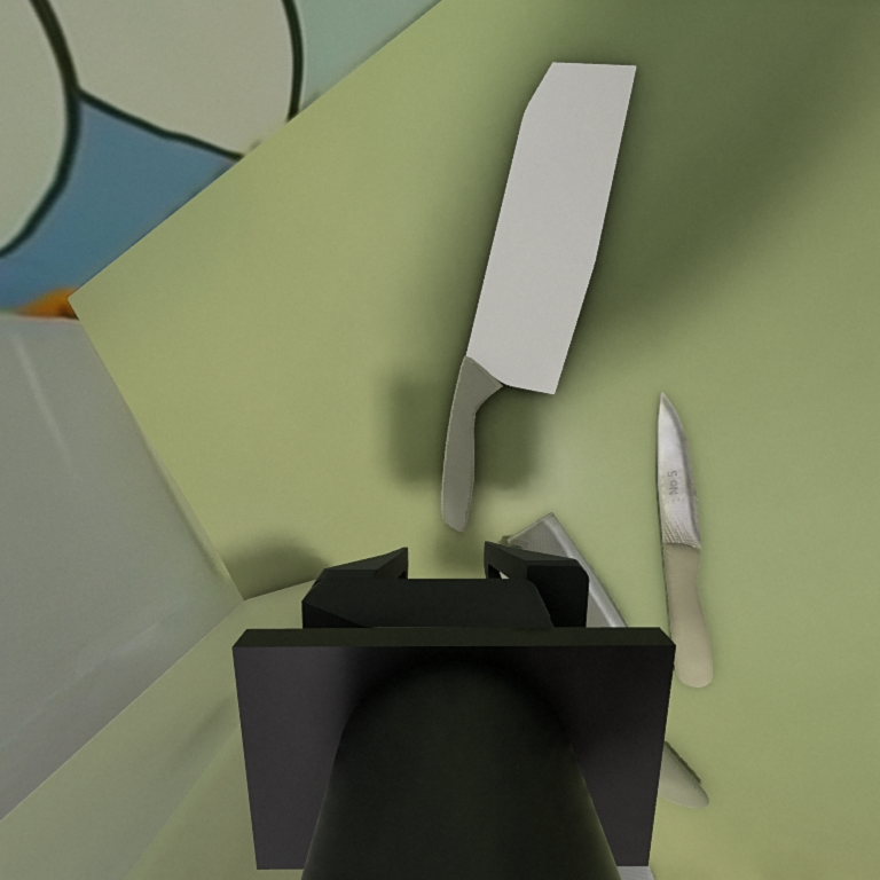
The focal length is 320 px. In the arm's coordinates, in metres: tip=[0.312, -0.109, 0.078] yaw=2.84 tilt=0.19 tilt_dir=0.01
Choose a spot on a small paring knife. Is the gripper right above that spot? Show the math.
Small paring knife: pixel (690, 633)
Where the gripper would land: (461, 506)
Gap right in the picture ≈ 0.170 m
Gap up in the picture ≈ -0.089 m
Picture right, in the arm's axes = (cos(yaw), sin(yaw)) = (cos(2.84), sin(2.84)) = (-0.955, 0.297)
Picture up, in the arm's axes = (-sin(yaw), cos(yaw)) = (-0.297, -0.955)
Move = gap right × picture right + gap up × picture up = 0.170 × (-0.955, 0.297) + (-0.089) × (-0.297, -0.955) = (-0.136, 0.135) m
New position = tip + move = (0.312, -0.109) + (-0.136, 0.135) = (0.176, 0.026) m
Distance to move = √((-0.136)² + 0.135²) = 0.192 m
Lined up (within 0.02 m)? 0.192 ≥ 0.02, so no
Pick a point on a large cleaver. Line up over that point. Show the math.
Large cleaver: pixel (547, 264)
Where the gripper would land: (461, 506)
Gap right in the picture ≈ 0.053 m
Gap up in the picture ≈ 0.166 m
Picture right, in the arm's axes = (cos(yaw), sin(yaw)) = (cos(2.84), sin(2.84)) = (-0.955, 0.297)
Picture up, in the arm's axes = (-sin(yaw), cos(yaw)) = (-0.297, -0.955)
Move = gap right × picture right + gap up × picture up = 0.053 × (-0.955, 0.297) + 0.166 × (-0.297, -0.955) = (-0.100, -0.143) m
New position = tip + move = (0.312, -0.109) + (-0.100, -0.143) = (0.212, -0.252) m
Distance to move = √((-0.100)² + (-0.143)²) = 0.174 m
Already lined up (within 0.02 m)? 0.174 ≥ 0.02, so no
